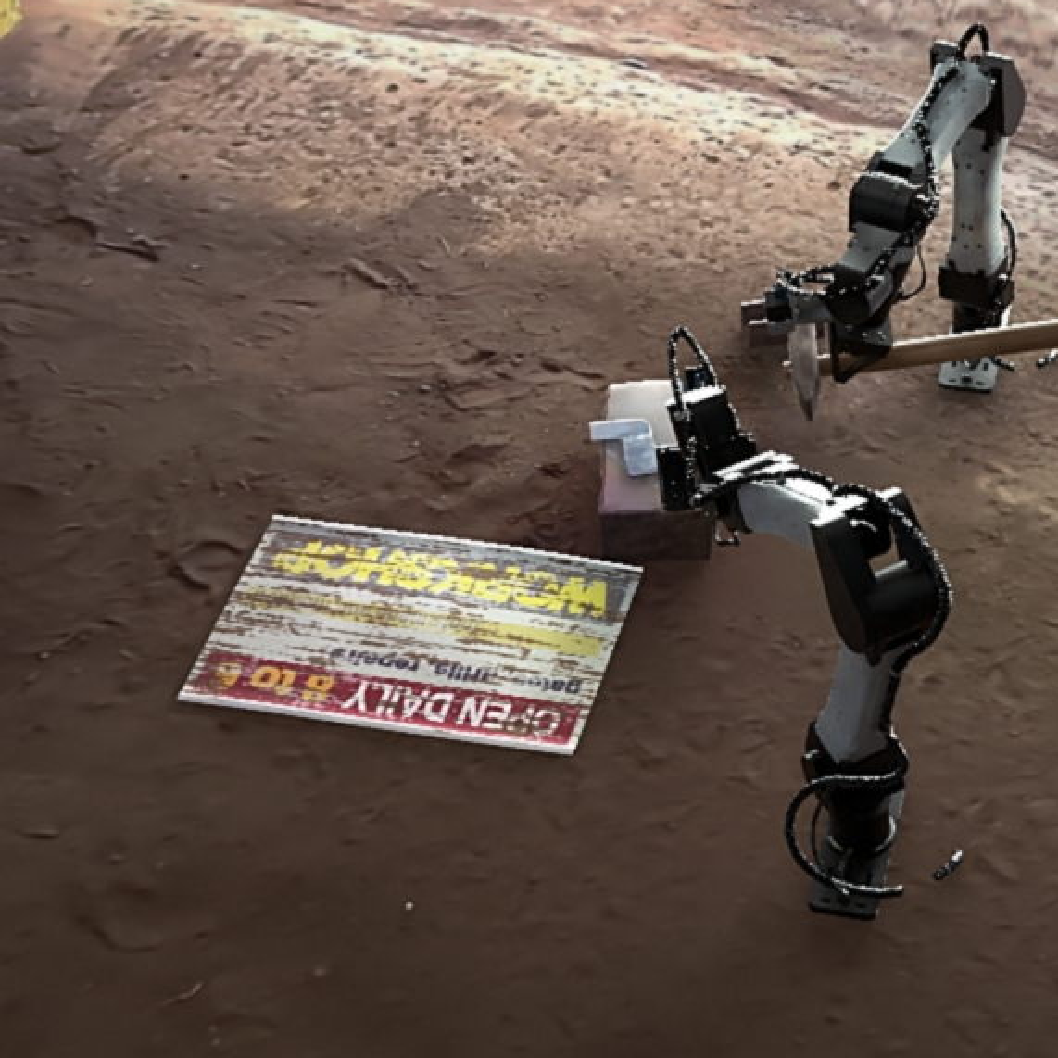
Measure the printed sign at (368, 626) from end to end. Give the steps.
Actual size ≈ 45.4 cm
Edge pixels: (226, 606), (609, 661)
Apparent size = √((609 − 226)² + (661 − 606)²) = 387 px
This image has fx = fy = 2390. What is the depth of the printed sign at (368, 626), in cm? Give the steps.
Distance from the camera = focal length × actual size ÷ apparent size = 2390 × 45.4 ÷ 387 = 280.4 cm
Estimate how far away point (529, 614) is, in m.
2.690
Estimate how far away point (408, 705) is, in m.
2.596
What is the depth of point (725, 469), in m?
2.344
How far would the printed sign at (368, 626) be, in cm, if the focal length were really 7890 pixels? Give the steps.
Distance from the camera = focal length × actual size ÷ apparent size = 7890 × 45.4 ÷ 387 = 925.6 cm
